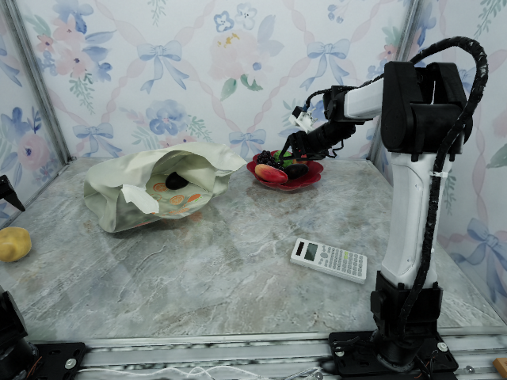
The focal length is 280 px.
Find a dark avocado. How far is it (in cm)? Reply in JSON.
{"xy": [170, 182], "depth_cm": 86.8}
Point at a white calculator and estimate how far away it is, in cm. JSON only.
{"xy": [317, 260], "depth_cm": 64.9}
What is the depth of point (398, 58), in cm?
94.8
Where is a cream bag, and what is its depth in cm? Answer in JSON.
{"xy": [140, 200], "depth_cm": 54.1}
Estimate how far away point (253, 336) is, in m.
0.513
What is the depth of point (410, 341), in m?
0.430
